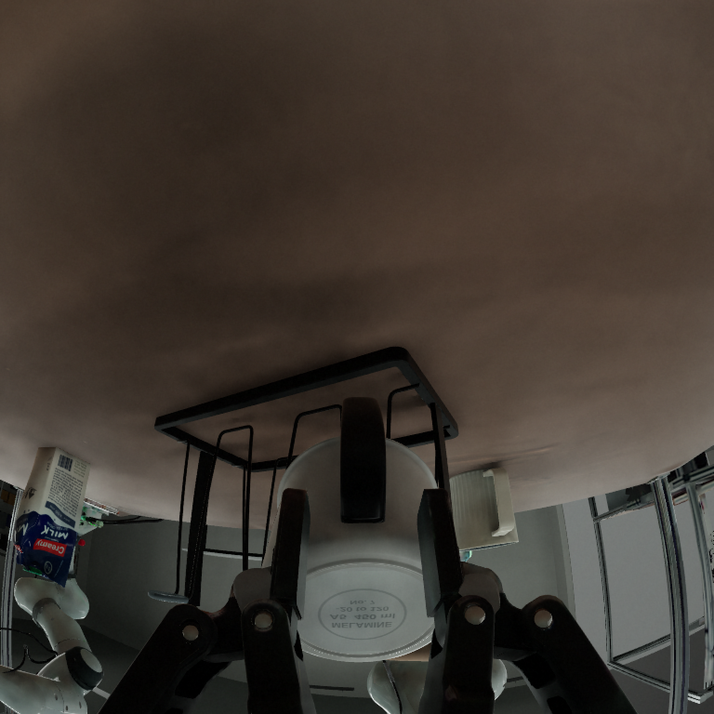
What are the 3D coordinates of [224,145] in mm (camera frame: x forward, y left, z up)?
(101, 44, 71)

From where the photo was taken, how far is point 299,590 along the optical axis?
0.083 m

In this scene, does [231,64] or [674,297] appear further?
[674,297]

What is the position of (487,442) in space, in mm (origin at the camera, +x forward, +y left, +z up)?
(333, -128, -84)

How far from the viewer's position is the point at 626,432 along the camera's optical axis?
13.72 inches

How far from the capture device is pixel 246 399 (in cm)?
23.1

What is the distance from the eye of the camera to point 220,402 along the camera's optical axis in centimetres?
24.3

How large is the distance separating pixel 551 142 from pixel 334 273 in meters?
0.103

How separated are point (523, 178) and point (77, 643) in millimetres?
1172

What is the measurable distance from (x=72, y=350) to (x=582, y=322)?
1.070ft

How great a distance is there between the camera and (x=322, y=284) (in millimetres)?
158

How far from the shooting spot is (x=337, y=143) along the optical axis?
0.103 m

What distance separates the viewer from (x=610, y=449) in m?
0.400

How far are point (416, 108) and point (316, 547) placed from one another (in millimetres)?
150

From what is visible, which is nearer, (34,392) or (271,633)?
(271,633)

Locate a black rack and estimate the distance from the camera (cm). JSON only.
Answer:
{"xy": [343, 369], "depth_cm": 20.4}

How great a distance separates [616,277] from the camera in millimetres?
149

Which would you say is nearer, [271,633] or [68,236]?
[271,633]
